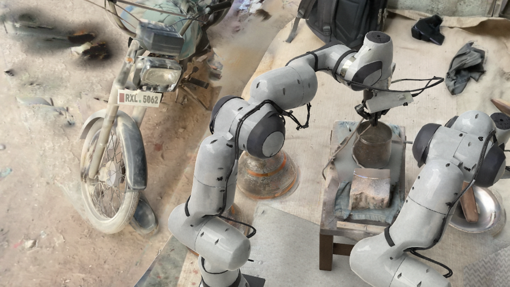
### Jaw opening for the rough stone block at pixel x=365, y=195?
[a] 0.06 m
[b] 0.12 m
b

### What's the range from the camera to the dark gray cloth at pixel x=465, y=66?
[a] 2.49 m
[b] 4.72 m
a

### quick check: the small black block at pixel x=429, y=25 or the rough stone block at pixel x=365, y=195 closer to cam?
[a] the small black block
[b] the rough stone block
b

